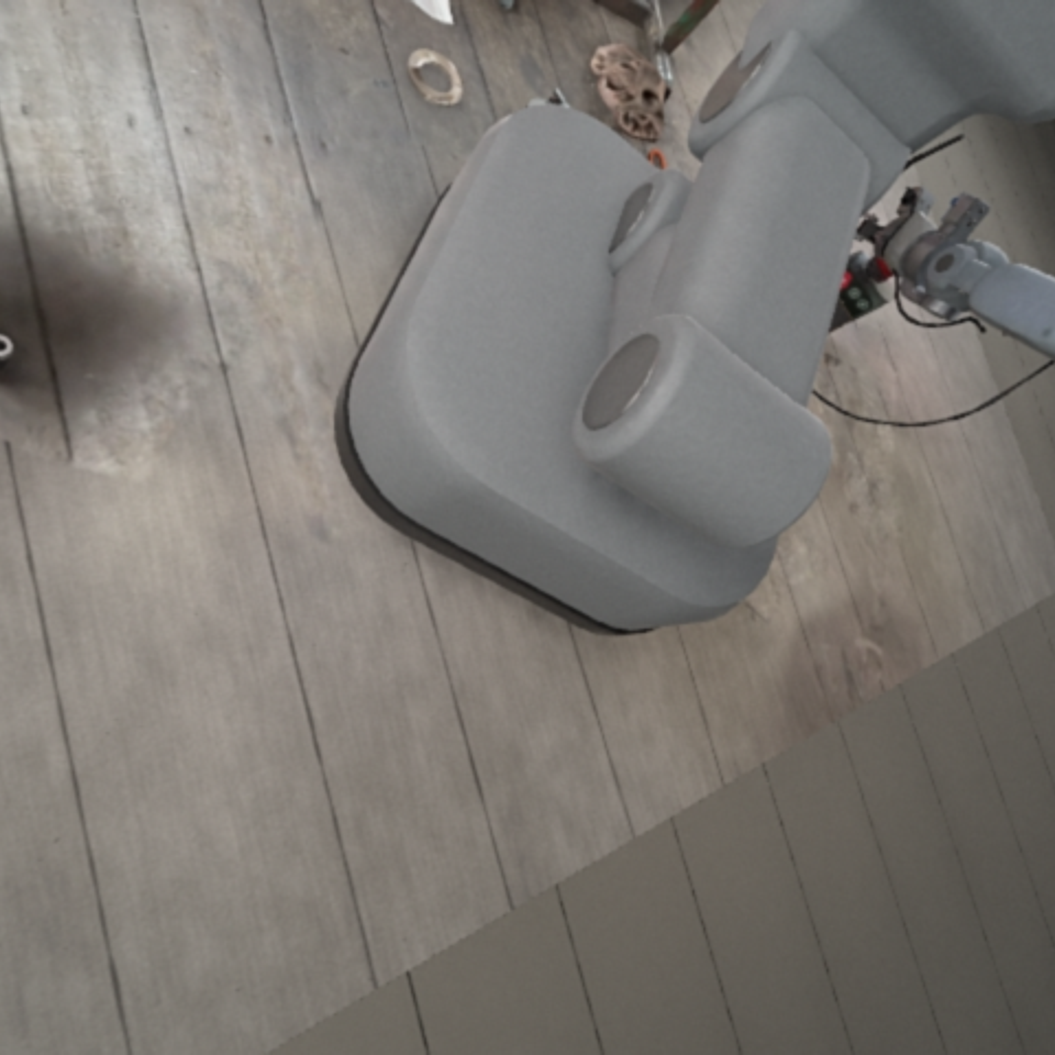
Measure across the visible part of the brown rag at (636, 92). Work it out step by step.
Actual size ≈ 20.5 cm
Endpoints: (612, 44), (659, 138)
Size in the image = √((659 − 612)² + (138 − 44)²) = 105 px
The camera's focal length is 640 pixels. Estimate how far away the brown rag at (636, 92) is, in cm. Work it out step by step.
Distance = focal length × actual size ÷ size in the image = 640 × 20.5 ÷ 105 = 125.0 cm
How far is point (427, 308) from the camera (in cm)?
66.0
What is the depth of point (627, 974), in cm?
88.8
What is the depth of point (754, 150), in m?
0.625
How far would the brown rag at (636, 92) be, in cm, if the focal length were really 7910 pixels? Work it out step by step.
Distance = focal length × actual size ÷ size in the image = 7910 × 20.5 ÷ 105 = 1544.3 cm
